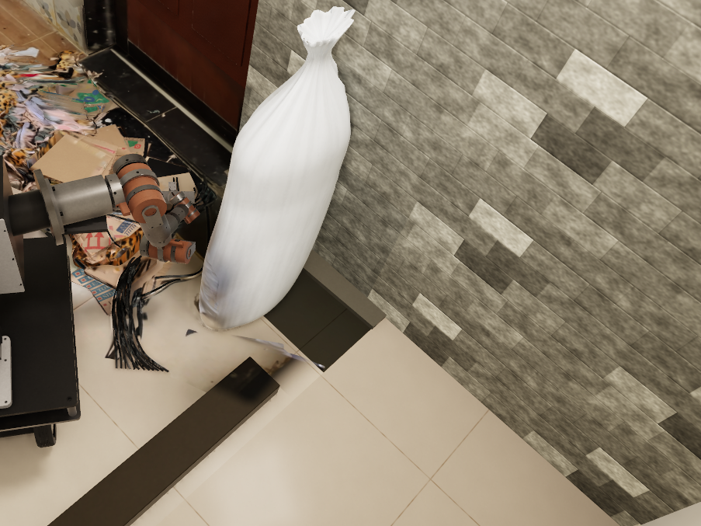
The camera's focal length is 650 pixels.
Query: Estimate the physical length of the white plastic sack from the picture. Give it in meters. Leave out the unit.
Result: 1.04
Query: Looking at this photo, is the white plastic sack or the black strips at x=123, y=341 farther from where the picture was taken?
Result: black strips
